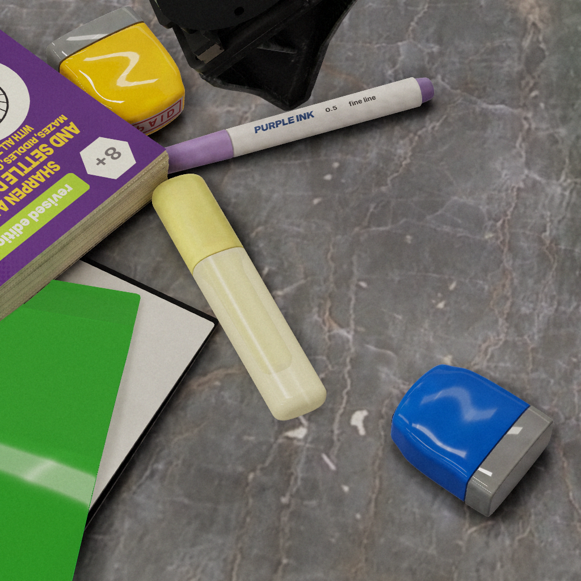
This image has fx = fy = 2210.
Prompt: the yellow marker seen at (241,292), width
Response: 23 mm

